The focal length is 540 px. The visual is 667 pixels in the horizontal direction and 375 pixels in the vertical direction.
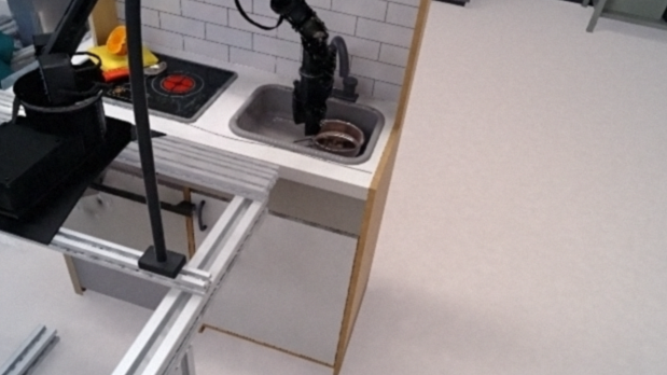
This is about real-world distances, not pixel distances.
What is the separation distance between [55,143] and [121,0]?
0.541 meters

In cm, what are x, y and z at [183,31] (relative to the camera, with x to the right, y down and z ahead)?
(-29.4, -30.6, 105.5)

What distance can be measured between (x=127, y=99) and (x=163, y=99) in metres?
0.058

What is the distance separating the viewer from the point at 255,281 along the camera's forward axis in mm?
1025

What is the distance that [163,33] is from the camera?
107.1cm

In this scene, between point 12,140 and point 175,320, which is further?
point 12,140

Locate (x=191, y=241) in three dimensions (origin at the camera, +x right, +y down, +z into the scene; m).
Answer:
(-0.268, 0.102, 1.010)

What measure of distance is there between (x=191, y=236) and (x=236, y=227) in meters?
0.363

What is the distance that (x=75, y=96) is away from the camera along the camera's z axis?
0.632 meters

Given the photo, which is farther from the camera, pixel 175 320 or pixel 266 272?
pixel 266 272

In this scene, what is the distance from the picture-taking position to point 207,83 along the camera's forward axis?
3.235 ft

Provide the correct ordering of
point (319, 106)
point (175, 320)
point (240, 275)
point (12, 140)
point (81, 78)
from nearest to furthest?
point (175, 320)
point (12, 140)
point (81, 78)
point (319, 106)
point (240, 275)

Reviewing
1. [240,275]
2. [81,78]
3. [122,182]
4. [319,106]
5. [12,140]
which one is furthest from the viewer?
[240,275]

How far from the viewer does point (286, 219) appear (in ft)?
2.955

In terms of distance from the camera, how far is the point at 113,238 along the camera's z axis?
42.23 inches

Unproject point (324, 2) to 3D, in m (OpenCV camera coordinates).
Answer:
(-0.015, -0.322, 0.936)

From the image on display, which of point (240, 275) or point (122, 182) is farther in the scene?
point (240, 275)

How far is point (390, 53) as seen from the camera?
957 millimetres

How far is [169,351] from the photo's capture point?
0.529 meters

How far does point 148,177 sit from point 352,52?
574 mm

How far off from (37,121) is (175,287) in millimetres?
273

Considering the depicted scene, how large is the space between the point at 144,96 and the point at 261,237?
1.704 feet

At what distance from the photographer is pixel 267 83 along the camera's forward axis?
101.7 cm
